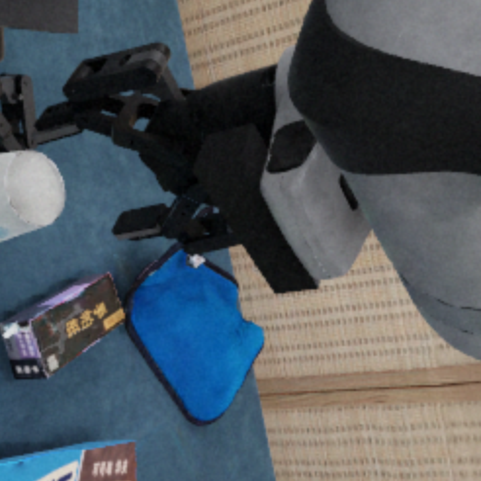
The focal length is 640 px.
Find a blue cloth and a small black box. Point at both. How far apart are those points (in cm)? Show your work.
Blue cloth: at (192, 354), depth ~ 70.5 cm
Small black box: at (87, 307), depth ~ 55.6 cm
Difference in the image plane ~ 10.3 cm
Depth difference = 70.5 - 55.6 = 14.9 cm
Straight-line distance = sqrt(difference in the image plane**2 + depth difference**2) = sqrt(10.3**2 + 14.9**2) = 18.1 cm
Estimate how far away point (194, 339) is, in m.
0.711
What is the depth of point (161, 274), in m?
0.634
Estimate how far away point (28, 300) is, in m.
0.542
